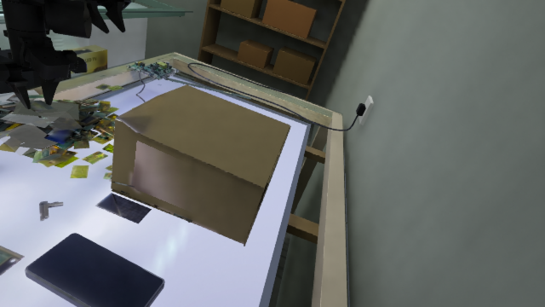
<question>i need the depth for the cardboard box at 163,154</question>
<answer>About 50 centimeters</answer>
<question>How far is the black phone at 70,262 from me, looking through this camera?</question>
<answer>About 41 centimeters</answer>
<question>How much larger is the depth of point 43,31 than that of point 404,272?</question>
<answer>About 12 centimeters</answer>
